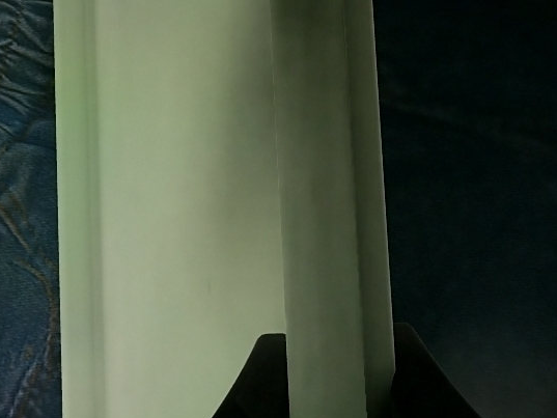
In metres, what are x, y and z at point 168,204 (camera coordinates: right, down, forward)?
(-0.029, -0.001, 0.199)

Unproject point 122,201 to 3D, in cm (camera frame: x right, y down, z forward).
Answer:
(-5.3, -0.2, 26.2)

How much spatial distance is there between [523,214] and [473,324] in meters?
0.048

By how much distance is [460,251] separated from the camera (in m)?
0.307

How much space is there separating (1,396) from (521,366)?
218mm

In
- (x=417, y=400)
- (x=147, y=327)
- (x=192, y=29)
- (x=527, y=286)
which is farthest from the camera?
(x=527, y=286)

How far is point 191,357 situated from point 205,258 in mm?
27

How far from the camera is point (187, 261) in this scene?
7.14 inches

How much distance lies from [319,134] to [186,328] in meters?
0.113

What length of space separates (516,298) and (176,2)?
7.33 inches

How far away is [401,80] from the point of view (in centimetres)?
32.2

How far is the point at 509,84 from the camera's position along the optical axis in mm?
312

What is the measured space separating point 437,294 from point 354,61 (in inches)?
8.97

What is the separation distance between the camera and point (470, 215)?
30.8cm

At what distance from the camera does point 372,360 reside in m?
0.089

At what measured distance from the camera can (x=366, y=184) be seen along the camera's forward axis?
0.092 metres

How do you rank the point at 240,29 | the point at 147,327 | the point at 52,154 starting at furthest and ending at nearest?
the point at 52,154 → the point at 147,327 → the point at 240,29

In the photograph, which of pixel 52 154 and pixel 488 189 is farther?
pixel 52 154

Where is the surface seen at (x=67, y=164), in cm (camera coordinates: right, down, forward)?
(-8.8, -1.9, 31.8)

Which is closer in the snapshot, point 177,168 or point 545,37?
point 177,168

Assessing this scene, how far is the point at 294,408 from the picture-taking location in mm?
80

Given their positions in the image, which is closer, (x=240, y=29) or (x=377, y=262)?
(x=377, y=262)

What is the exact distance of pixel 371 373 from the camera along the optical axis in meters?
0.089
